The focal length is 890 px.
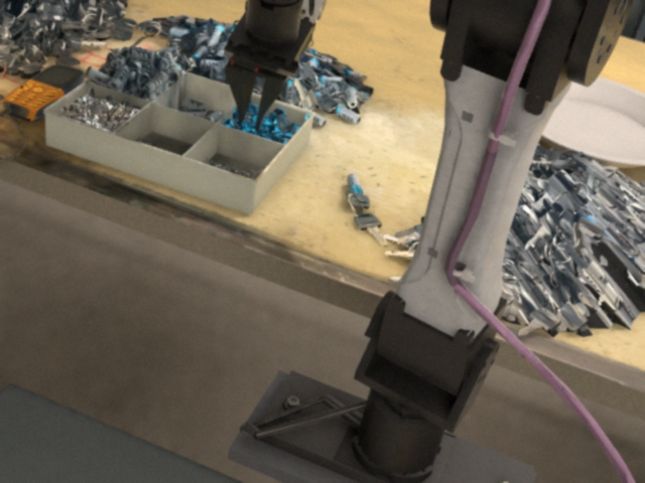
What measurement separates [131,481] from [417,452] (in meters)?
0.455

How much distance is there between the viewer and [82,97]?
101.1cm

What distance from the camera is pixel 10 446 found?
3.280 feet

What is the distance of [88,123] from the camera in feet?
3.192

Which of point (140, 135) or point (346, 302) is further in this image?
point (140, 135)

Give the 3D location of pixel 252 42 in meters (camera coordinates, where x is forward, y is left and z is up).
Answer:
(0.938, 0.074, 0.210)

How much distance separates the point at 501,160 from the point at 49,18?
0.868 metres

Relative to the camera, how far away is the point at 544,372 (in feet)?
1.895

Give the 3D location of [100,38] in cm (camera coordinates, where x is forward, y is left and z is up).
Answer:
(121.9, 30.5, 27.9)

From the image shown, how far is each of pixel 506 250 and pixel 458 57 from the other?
451 millimetres

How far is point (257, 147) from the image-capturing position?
3.271ft

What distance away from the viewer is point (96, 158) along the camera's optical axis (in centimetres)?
96.8

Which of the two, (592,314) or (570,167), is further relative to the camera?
(570,167)

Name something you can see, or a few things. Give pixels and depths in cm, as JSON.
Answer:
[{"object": "grey compartment box", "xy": [179, 142], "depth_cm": 102.6}]

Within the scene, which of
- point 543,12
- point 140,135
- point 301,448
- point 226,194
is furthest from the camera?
point 140,135

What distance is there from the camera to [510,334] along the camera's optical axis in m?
0.578

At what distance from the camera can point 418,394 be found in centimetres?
64.0

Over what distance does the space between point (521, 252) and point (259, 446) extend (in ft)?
1.222
